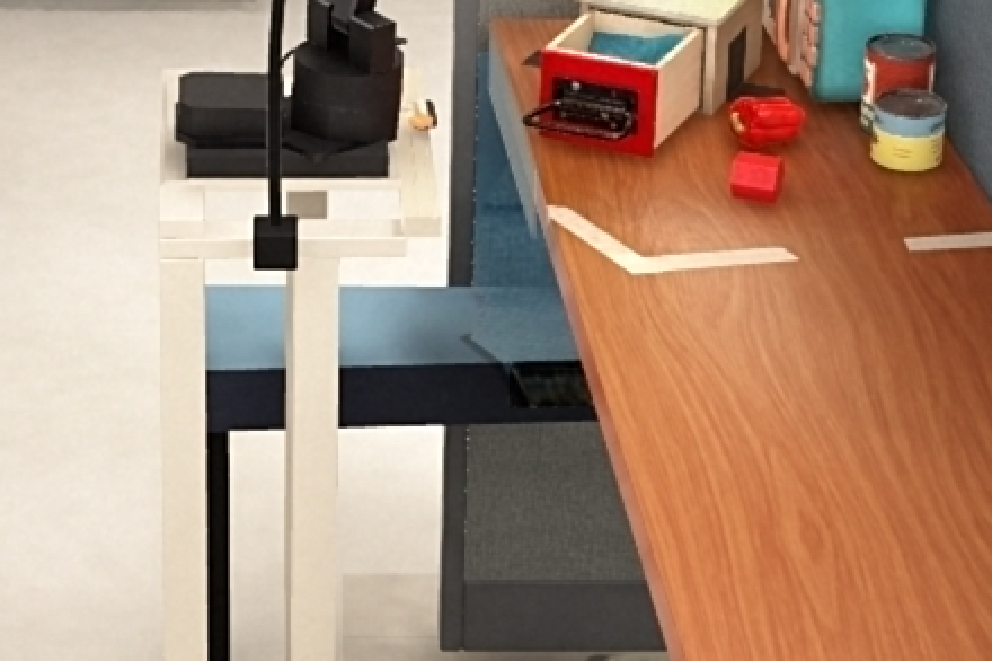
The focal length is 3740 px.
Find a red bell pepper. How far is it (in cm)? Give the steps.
Position in the image: (763, 116)
Edge pixels: (728, 121), (802, 121)
Apparent span = 802 - 728 = 74 px
Real span: about 7.1 cm
Depth = focal length * real span / apparent span = 3740 * 7.1 / 74 = 358.8 cm
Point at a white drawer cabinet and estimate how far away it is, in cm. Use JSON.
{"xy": [706, 19], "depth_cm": 350.5}
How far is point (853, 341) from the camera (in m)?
3.137
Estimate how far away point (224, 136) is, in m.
3.379
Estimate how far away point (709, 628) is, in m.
2.715
